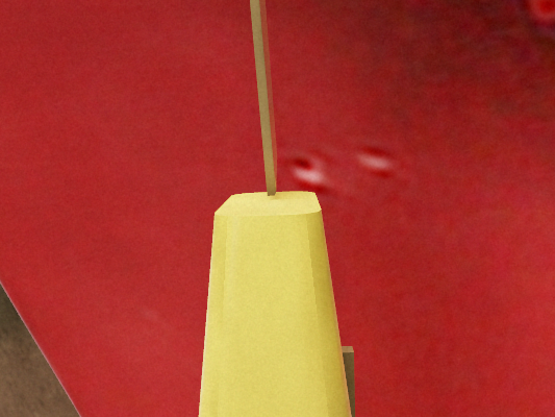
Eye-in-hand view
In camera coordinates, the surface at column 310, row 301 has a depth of 2in.
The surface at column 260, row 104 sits 3in from the camera.
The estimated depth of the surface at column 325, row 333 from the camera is 2in.
